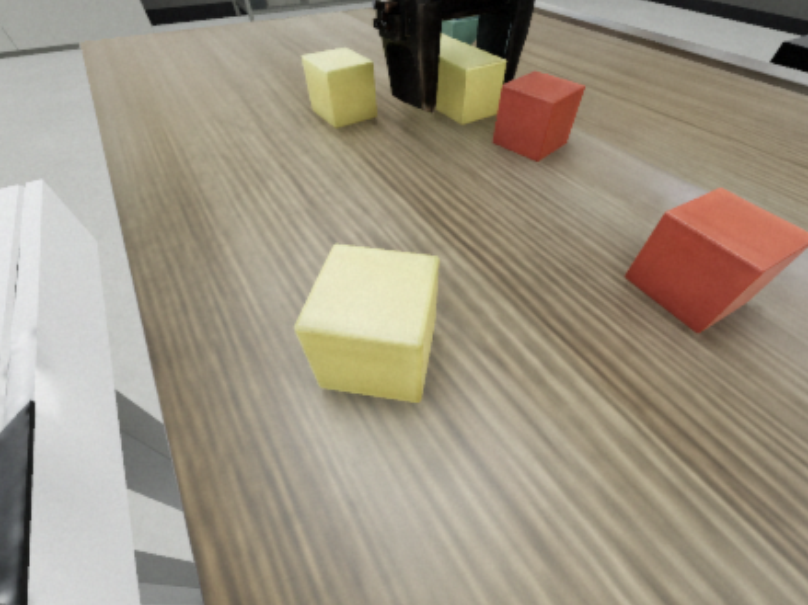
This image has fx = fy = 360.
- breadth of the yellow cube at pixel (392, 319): 3.2 cm
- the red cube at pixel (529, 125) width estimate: 4.0 cm
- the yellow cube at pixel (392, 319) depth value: 7.8 cm
